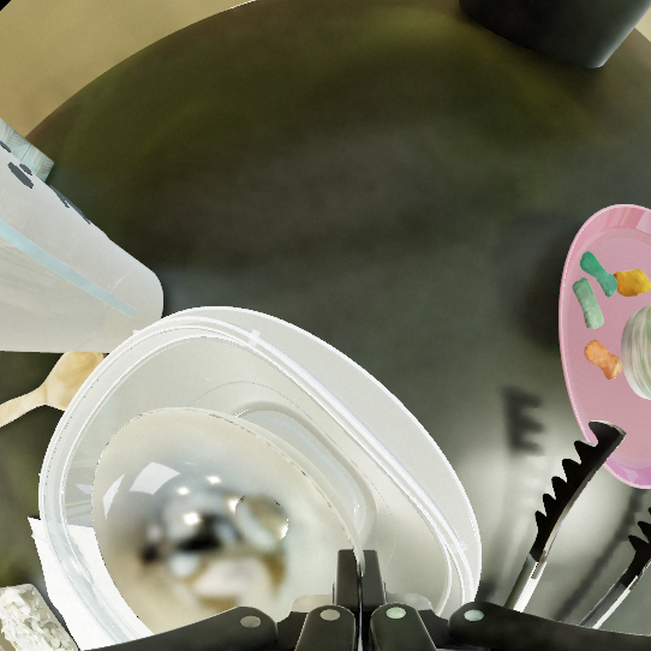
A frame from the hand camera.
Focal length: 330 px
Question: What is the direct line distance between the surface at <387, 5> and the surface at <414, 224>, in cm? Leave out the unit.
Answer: 30.3

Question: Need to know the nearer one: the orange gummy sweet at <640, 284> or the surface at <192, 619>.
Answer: surface at <192, 619>

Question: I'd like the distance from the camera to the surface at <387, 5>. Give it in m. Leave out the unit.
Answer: 0.239

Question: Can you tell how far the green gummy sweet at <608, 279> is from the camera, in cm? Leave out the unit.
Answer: 14.8

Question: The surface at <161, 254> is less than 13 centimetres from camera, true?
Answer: No

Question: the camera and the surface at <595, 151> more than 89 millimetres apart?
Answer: Yes

